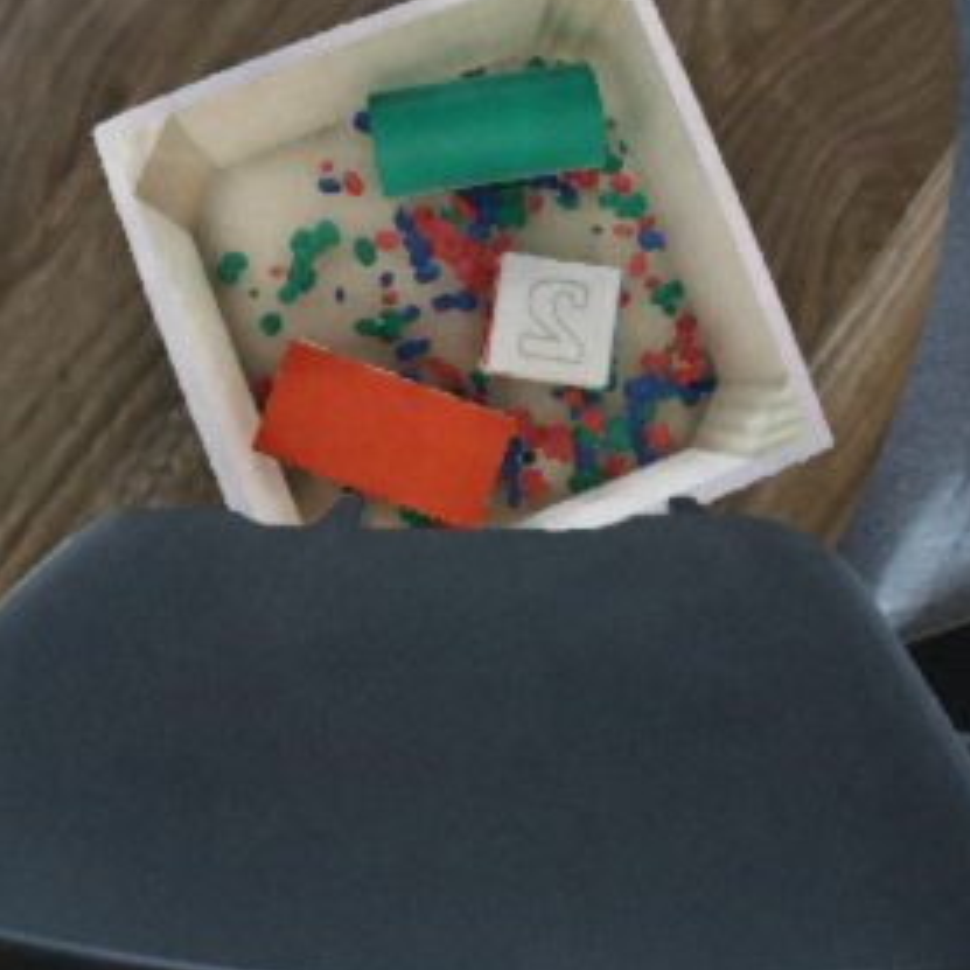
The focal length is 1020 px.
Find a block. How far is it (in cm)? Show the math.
Pixel: (569, 323)
Endpoints: (487, 311), (615, 329)
Size in pixels = sqrt((615 - 487)^2 + (329 - 311)^2) = 129 px
Physical size: about 3.2 cm
Distance from the camera = focal length * physical size / size in pixels = 1020 * 3.2 / 129 = 25.3 cm
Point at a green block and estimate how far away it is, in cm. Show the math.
Pixel: (527, 103)
Endpoints: (375, 146), (602, 110)
Size in pixels = sqrt((602 - 375)^2 + (146 - 110)^2) = 230 px
Physical size: about 5.8 cm
Distance from the camera = focal length * physical size / size in pixels = 1020 * 5.8 / 230 = 25.7 cm
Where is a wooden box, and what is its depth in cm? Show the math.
Pixel: (176, 166)
Endpoints: (182, 394), (731, 183)
Size in pixels = sqrt((731 - 182)^2 + (394 - 183)^2) = 588 px
Physical size: about 13.2 cm
Distance from the camera = focal length * physical size / size in pixels = 1020 * 13.2 / 588 = 22.9 cm
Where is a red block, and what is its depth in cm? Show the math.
Pixel: (432, 439)
Endpoints: (269, 392), (496, 476)
Size in pixels = sqrt((496 - 269)^2 + (476 - 392)^2) = 242 px
Physical size: about 5.9 cm
Distance from the camera = focal length * physical size / size in pixels = 1020 * 5.9 / 242 = 24.9 cm
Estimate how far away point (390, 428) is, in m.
0.246
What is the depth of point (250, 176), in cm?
27.2
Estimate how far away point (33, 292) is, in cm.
26.9
